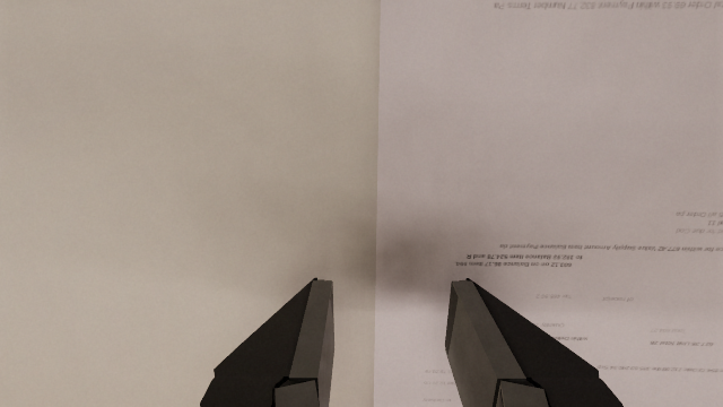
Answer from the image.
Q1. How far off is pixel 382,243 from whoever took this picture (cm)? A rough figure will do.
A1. 12 centimetres

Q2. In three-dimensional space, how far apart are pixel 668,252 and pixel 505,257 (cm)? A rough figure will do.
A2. 5 centimetres

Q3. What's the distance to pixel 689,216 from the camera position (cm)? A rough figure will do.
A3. 11 centimetres

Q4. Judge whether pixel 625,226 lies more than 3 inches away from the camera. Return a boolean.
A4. True

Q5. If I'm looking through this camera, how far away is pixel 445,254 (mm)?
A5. 117 millimetres

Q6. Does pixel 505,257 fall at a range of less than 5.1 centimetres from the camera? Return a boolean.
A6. False

